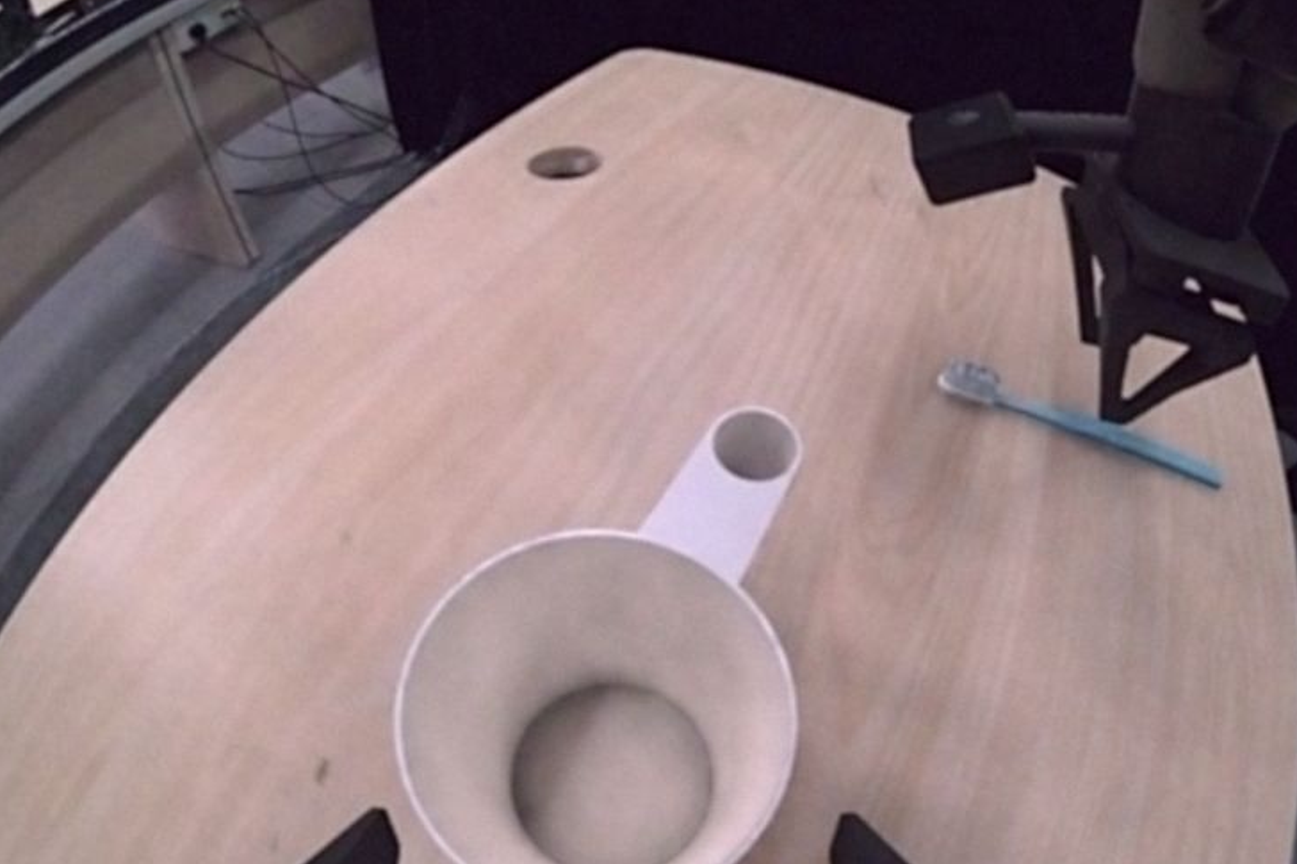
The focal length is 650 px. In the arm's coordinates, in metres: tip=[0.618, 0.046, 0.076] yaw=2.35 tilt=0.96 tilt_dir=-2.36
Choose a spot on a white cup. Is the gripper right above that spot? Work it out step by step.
White cup: at (578, 754)
Spot straight below the gripper: (620, 849)
Error right in the picture ≈ -0.014 m
Error up in the picture ≈ 0.031 m
Picture right, in the arm's axes = (cos(yaw), sin(yaw)) = (cos(2.35), sin(2.35)) = (-0.703, 0.711)
Picture up, in the arm's axes = (-sin(yaw), cos(yaw)) = (-0.711, -0.703)
Move = error right × picture right + error up × picture up = -0.014 × (-0.703, 0.711) + 0.031 × (-0.711, -0.703) = (-0.012, -0.032) m
Goal = tip + move = (0.618, 0.046) + (-0.012, -0.032) = (0.606, 0.014) m
Length of the move = √((-0.012)² + (-0.032)²) = 0.034 m
Lined up (within 0.02 m)? 0.034 ≥ 0.02, so no
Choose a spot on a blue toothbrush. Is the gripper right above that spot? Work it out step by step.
Blue toothbrush: at (964, 387)
Spot straight below the gripper: (620, 849)
Error right in the picture ≈ 0.157 m
Error up in the picture ≈ 0.186 m
Picture right, in the arm's axes = (cos(yaw), sin(yaw)) = (cos(2.35), sin(2.35)) = (-0.703, 0.711)
Picture up, in the arm's axes = (-sin(yaw), cos(yaw)) = (-0.711, -0.703)
Move = error right × picture right + error up × picture up = 0.157 × (-0.703, 0.711) + 0.186 × (-0.711, -0.703) = (-0.243, -0.019) m
Goal = tip + move = (0.618, 0.046) + (-0.243, -0.019) = (0.375, 0.027) m
Length of the move = √((-0.243)² + (-0.019)²) = 0.244 m
Lined up (within 0.02 m)? 0.244 ≥ 0.02, so no
